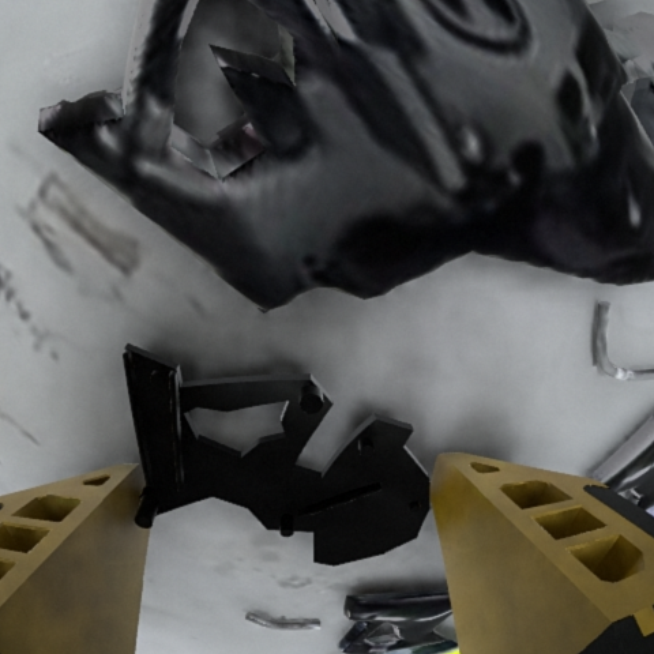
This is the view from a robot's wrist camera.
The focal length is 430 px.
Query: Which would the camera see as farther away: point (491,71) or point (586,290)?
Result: Point (586,290).
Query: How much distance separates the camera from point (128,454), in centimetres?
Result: 8.8cm.
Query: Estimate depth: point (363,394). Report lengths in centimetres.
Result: 8.7cm.
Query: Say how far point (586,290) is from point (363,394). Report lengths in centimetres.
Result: 5.5cm.
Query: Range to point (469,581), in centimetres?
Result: 7.2cm.
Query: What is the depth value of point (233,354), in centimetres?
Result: 8.1cm.
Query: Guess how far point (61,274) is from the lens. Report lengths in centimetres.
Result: 7.1cm.
